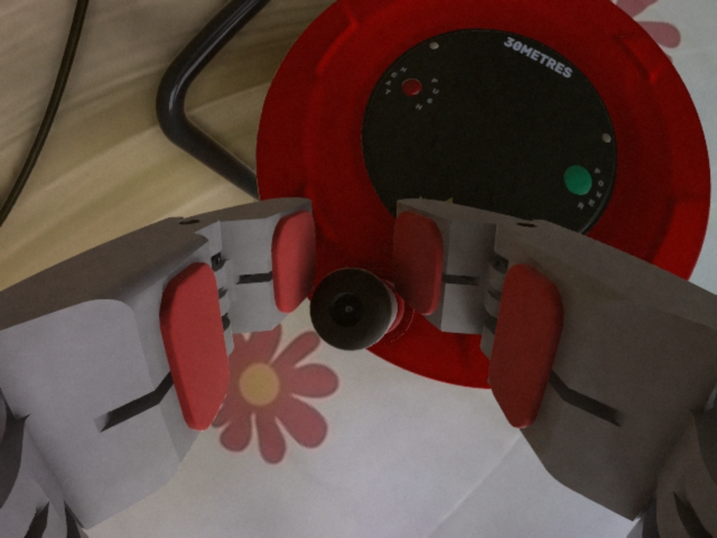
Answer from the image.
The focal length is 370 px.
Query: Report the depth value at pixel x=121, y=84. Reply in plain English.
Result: 167 mm, roughly.
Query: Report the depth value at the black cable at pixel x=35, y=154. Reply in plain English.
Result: 137 mm, roughly.
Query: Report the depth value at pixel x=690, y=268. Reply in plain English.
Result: 122 mm, roughly.
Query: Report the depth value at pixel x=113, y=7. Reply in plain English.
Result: 129 mm, roughly.
